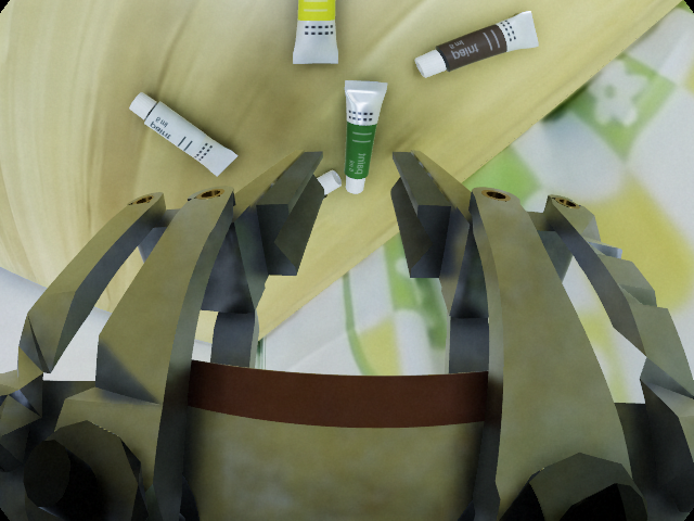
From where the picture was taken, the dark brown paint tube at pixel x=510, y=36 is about 8.9 centimetres away.
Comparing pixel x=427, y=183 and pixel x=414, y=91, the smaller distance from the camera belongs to pixel x=427, y=183.
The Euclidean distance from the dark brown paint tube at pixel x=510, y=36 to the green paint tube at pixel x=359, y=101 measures 7.8 centimetres.
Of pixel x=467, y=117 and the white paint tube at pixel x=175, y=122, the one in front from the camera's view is the white paint tube at pixel x=175, y=122.
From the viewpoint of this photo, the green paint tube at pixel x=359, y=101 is 12.1 centimetres away.
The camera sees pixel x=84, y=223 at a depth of 16.7 centimetres.
